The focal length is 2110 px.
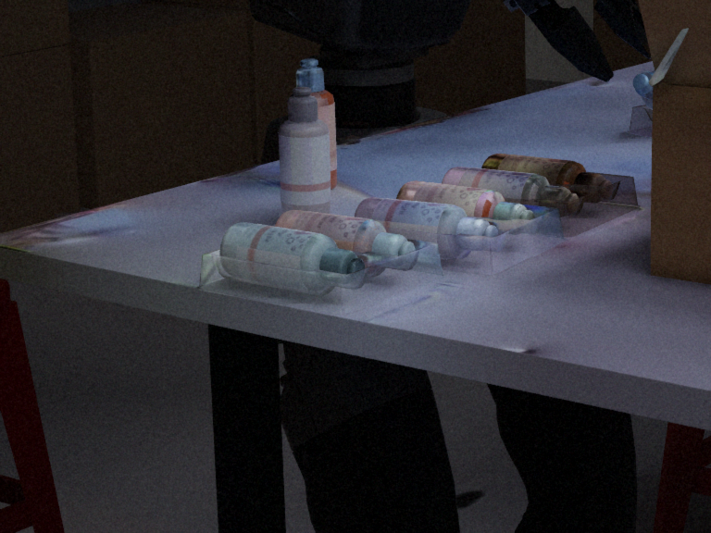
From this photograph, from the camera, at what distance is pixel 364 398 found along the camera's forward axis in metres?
1.470

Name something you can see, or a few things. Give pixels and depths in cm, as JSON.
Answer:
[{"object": "container", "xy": [276, 285], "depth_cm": 102.1}, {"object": "white bottle", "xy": [310, 159], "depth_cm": 116.7}]

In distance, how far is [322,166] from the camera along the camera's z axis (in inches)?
46.14

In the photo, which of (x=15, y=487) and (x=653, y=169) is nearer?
(x=653, y=169)

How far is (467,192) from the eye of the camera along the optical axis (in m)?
1.121

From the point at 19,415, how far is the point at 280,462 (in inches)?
46.59

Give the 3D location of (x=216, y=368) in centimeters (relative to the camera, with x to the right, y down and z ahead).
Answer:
(-8.0, 5.9, 121.1)

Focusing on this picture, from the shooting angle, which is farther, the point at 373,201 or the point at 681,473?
the point at 681,473

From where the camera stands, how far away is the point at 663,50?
39.98 inches

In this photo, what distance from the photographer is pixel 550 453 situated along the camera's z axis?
1677 mm

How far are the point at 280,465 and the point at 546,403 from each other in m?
0.487

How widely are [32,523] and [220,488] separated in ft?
3.950

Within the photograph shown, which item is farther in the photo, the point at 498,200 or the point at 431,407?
the point at 431,407

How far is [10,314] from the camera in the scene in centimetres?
233.8

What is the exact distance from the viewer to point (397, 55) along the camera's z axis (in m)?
1.588

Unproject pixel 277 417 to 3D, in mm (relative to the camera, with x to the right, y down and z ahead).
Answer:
(-45, 87, 1212)

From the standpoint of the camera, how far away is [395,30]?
1539 millimetres

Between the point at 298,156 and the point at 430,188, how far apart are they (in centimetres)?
8.1
